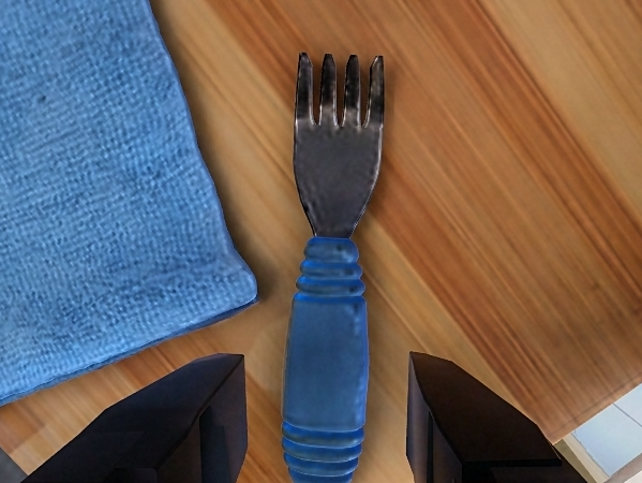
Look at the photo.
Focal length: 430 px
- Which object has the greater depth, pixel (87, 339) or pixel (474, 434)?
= pixel (87, 339)
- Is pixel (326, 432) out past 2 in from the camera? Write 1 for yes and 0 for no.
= 1
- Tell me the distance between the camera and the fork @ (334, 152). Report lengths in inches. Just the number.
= 4.9
